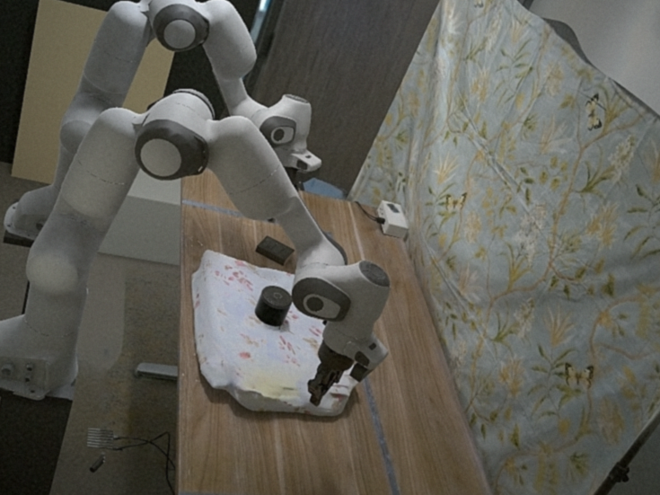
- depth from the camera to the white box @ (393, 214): 9.0 feet
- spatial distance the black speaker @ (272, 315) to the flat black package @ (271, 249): 1.3 feet
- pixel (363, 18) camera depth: 12.1 feet
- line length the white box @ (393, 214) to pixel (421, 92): 1.3 feet
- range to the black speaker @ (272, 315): 6.7 feet
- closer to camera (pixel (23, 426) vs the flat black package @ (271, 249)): pixel (23, 426)
